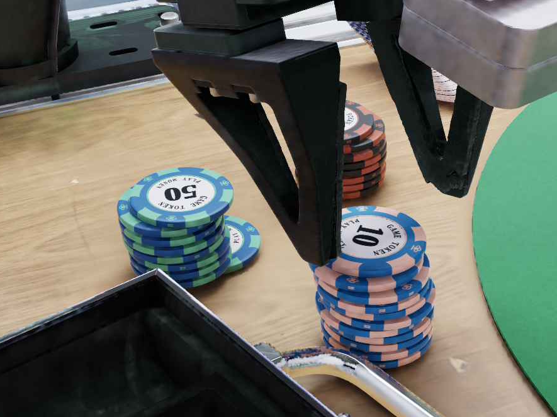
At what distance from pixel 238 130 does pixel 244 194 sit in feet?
0.443

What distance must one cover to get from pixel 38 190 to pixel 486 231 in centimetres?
19.5

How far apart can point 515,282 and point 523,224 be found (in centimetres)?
4.1

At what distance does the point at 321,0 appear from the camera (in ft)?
1.028

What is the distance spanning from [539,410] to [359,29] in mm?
267

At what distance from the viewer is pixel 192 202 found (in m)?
0.407

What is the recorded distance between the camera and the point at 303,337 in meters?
0.390

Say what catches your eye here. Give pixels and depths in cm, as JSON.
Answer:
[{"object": "black orange poker chip", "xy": [376, 130], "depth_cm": 46.7}, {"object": "blue green poker chip", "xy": [175, 195], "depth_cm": 41.2}, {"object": "blue pink poker chip", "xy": [321, 272], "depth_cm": 36.2}]

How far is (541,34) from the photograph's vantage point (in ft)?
0.813

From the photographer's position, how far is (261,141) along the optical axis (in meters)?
0.343

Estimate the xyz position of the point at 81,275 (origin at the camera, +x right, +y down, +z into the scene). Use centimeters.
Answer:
(-7.7, 2.6, 42.5)

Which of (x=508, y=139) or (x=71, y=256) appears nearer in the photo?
(x=71, y=256)

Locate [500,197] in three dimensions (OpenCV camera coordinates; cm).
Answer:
(9.4, -0.5, 46.0)

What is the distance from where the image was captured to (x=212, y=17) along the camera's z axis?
308 mm

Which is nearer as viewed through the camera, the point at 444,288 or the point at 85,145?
the point at 444,288

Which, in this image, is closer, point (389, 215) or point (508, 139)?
point (389, 215)

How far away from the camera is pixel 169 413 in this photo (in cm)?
32.6

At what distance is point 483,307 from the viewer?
0.402 meters
